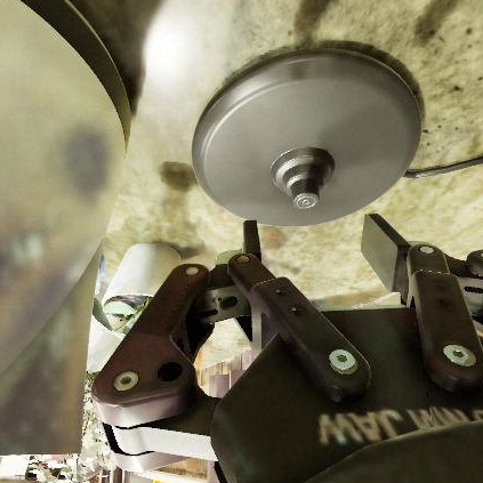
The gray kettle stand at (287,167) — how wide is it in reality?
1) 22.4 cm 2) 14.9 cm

2

